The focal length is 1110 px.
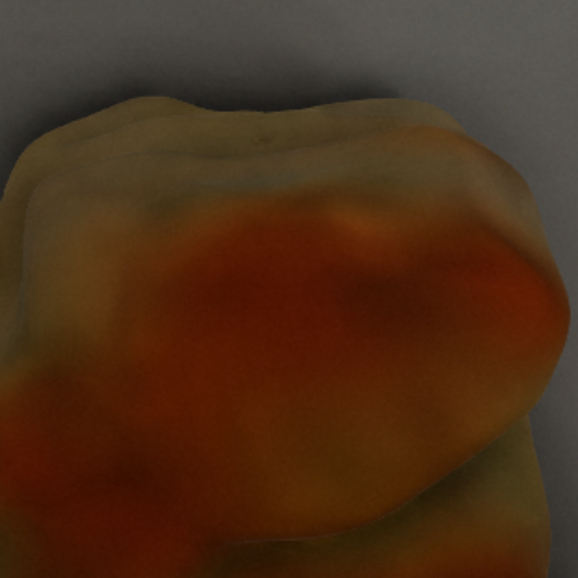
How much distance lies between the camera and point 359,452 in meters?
0.095

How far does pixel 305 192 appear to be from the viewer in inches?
3.53

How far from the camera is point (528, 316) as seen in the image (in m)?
0.093

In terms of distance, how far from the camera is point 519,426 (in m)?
0.112

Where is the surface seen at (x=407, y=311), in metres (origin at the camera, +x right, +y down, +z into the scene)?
(0.010, 0.002, 0.093)

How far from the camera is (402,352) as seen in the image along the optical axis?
0.309 feet

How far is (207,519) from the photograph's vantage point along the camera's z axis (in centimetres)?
9.6

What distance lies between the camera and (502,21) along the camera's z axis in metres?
0.128

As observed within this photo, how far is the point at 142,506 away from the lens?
3.85 inches

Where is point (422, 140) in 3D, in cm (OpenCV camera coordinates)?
(1.2, -1.3, 9.8)

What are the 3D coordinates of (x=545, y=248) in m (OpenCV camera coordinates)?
(0.022, -0.004, 0.098)

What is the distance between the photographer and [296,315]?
3.59 inches
